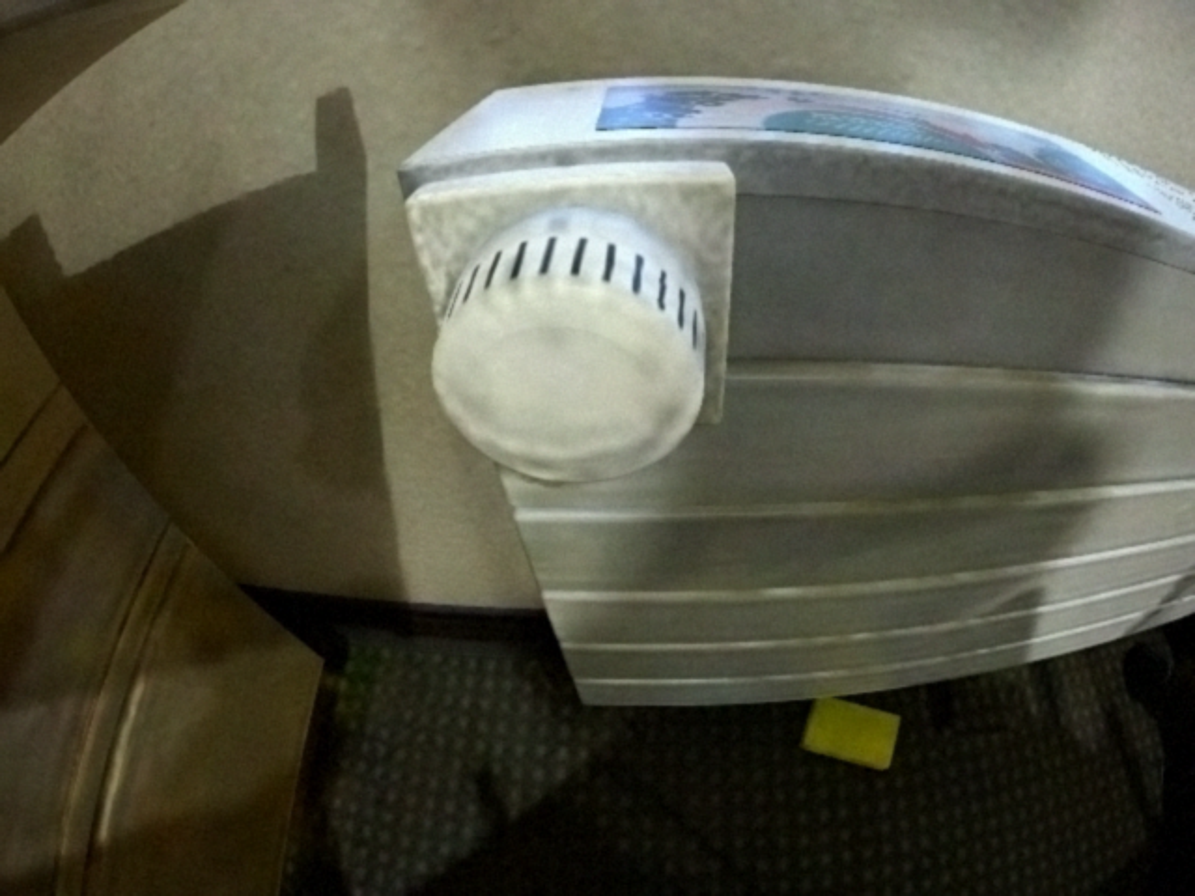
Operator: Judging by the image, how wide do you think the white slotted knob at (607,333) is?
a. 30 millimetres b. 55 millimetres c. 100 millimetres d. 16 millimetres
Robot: b
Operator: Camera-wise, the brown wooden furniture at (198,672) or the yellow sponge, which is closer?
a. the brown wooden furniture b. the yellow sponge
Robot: a
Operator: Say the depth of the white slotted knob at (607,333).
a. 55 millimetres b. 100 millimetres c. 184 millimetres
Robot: b
